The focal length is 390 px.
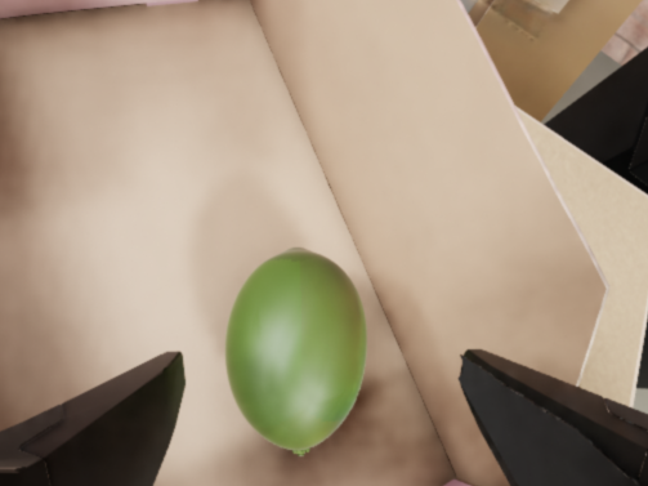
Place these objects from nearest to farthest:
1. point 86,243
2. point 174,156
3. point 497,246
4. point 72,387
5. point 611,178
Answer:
point 497,246
point 72,387
point 86,243
point 174,156
point 611,178

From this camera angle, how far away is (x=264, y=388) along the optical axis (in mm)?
129

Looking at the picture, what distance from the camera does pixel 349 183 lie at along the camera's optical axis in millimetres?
203

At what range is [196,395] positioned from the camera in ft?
0.549

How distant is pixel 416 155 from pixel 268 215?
8.5cm

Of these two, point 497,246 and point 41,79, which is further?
point 41,79

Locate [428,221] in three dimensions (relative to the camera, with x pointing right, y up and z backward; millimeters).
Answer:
(41, 8, -158)

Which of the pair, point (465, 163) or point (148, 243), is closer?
point (465, 163)

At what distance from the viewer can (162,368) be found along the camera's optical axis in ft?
0.281

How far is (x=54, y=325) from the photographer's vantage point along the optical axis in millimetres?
160

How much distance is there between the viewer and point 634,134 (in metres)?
0.381

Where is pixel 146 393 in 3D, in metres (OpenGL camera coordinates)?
(-0.037, -0.031, -0.076)

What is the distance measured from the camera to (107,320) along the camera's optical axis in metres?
0.167

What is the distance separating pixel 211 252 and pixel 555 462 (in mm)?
160

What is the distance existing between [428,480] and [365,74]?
190 millimetres

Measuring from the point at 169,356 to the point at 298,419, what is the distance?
5.7 centimetres

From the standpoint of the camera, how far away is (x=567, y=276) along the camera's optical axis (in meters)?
0.114
